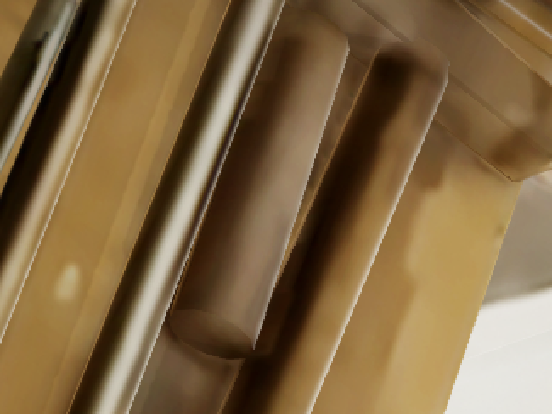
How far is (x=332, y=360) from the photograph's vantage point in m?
0.586

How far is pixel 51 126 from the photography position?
0.556 meters

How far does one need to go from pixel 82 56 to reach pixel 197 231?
0.162ft

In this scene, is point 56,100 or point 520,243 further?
point 520,243

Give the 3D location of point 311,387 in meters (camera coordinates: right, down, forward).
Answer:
(0.008, 0.040, 0.576)

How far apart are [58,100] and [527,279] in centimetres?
37.0

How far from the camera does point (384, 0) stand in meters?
0.616

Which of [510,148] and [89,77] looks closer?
[89,77]

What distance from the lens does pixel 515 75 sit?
2.085 ft

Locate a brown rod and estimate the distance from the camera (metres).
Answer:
(410, 85), 0.614 metres

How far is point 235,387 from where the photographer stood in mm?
574

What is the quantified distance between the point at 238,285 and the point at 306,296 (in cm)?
1.9

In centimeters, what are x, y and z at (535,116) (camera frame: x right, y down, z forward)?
(6.3, -2.2, 63.7)

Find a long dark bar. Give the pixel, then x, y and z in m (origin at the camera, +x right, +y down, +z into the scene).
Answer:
(33, 48), at (-0.052, -0.034, 0.568)

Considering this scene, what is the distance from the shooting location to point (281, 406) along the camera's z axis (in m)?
0.569

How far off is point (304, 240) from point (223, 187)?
0.023 metres

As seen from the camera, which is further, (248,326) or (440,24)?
(440,24)

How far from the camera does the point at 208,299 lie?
0.568m

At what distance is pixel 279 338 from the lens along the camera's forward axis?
577 mm
